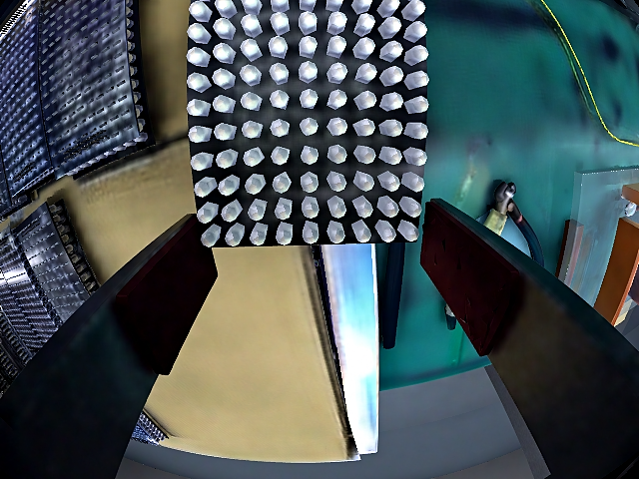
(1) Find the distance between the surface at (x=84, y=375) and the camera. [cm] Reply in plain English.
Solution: Close to 2.7cm.
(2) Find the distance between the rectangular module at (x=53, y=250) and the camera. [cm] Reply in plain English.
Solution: Close to 11.9cm.
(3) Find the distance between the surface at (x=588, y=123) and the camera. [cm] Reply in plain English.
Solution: Close to 12.5cm.
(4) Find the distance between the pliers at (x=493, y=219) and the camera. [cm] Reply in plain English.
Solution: Close to 15.0cm.
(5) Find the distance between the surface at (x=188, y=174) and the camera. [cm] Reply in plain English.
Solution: Close to 12.2cm.
